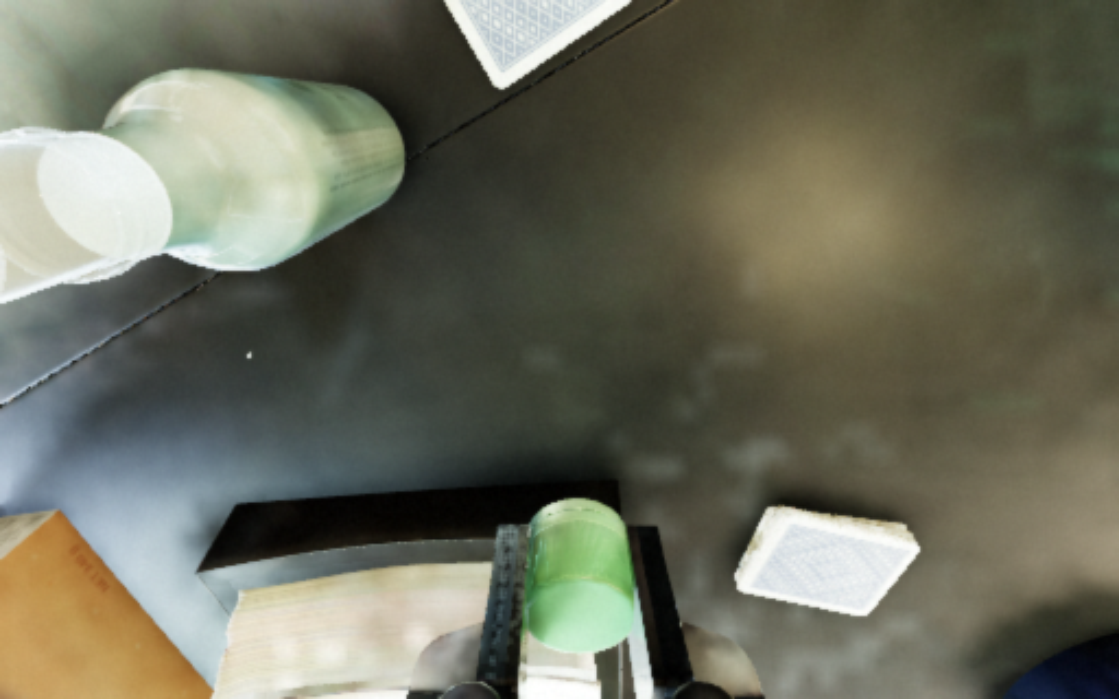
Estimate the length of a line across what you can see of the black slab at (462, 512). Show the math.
Physical size: about 21.9 cm
Edges: (196, 568), (617, 480)
Size in pixels = sqrt((617 - 196)^2 + (568 - 480)^2) = 430 px
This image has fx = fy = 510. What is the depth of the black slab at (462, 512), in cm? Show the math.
Depth = focal length * physical size / size in pixels = 510 * 21.9 / 430 = 26.0 cm
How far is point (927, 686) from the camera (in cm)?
38.1
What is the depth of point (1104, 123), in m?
0.216
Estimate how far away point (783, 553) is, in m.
0.296
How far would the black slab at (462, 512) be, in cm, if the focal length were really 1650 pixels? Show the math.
Depth = focal length * physical size / size in pixels = 1650 * 21.9 / 430 = 84.0 cm
